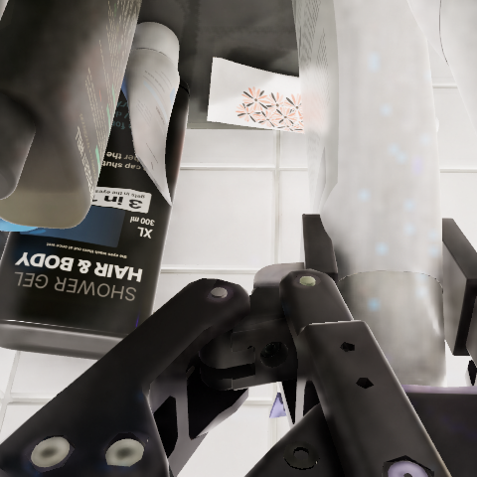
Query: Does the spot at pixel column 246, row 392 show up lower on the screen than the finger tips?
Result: Yes.
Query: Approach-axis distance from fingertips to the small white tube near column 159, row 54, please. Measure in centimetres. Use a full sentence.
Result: Projected onto the approach axis, the distance from the fingertips to the small white tube near column 159, row 54 comes to 15.7 cm.
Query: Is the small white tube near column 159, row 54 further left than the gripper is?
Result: Yes
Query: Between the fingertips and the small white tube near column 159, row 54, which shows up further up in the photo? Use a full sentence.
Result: In the photo, the small white tube near column 159, row 54 appears further up.
